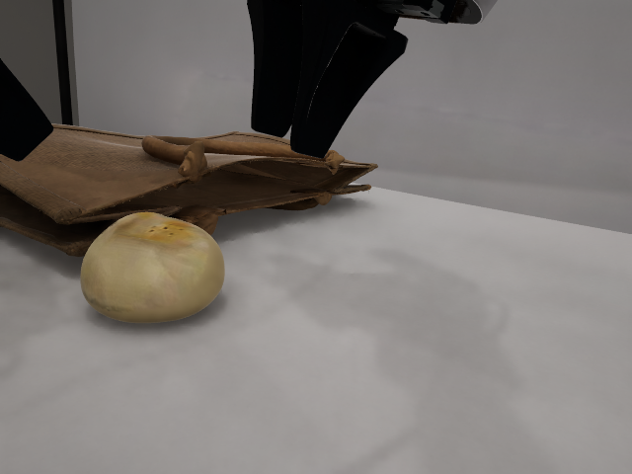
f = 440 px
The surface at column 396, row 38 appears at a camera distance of 21 cm.
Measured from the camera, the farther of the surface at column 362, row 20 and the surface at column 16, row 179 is the surface at column 16, row 179.
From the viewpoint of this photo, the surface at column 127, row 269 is 20 cm away.
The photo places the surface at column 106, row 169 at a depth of 34 cm.
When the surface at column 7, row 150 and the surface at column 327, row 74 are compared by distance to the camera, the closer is the surface at column 7, row 150.
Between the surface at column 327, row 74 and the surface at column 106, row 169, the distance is 21 cm.
